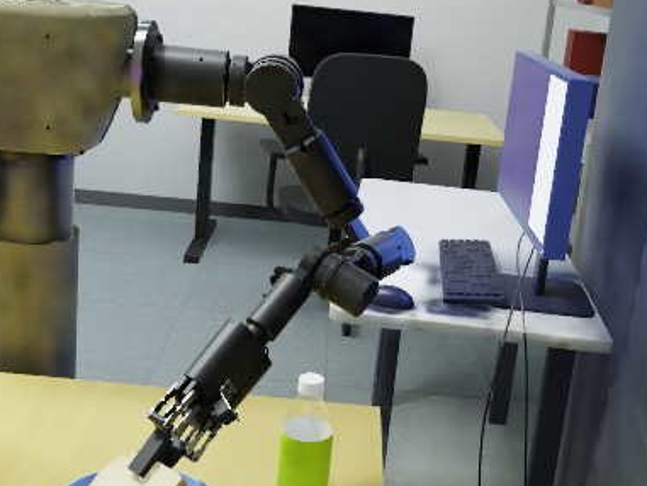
The monitor at (540, 141) lies at a distance from the green drink bottle at (304, 432) of about 0.94 metres.
Of the two, the monitor at (540, 141) and the green drink bottle at (304, 432), the one nearest the camera is the green drink bottle.
The range from the camera to the keyboard at (462, 260) is 2.18 metres.
Looking at pixel (231, 366) and pixel (598, 254), the one further back is pixel (598, 254).
Pixel (204, 384) lies at roughly 1.16 metres from the camera.
The keyboard at (462, 260) lies at a distance from pixel (204, 384) of about 1.13 metres.
The range from the camera to pixel (63, 146) is 1.47 metres.
The distance separating pixel (106, 16) and pixel (28, 17) is roughly 0.11 metres.
